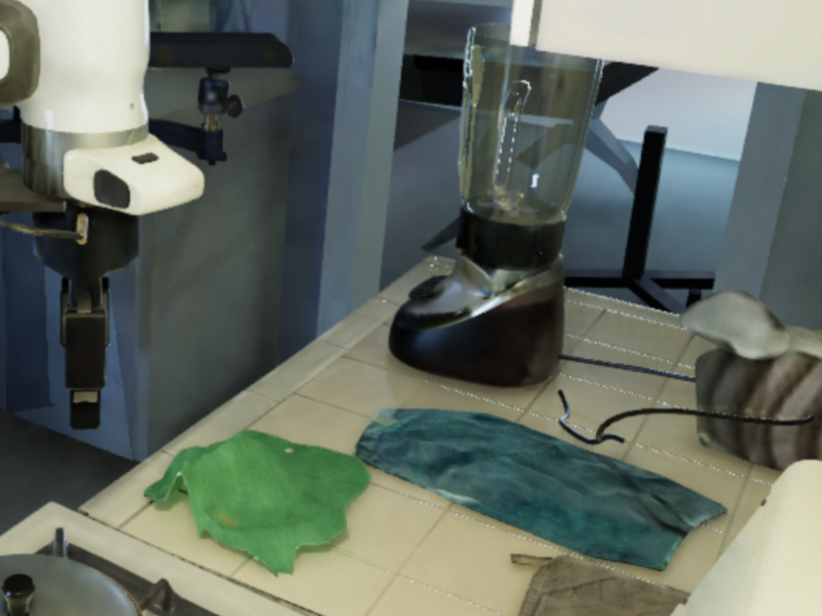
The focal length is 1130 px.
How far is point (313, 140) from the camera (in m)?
2.781
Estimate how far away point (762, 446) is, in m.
1.105
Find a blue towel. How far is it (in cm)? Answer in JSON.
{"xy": [455, 454], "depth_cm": 107.2}
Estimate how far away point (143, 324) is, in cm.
244.9
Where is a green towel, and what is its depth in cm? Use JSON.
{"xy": [308, 494], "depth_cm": 99.9}
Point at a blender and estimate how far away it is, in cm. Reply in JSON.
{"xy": [488, 307], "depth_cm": 121.0}
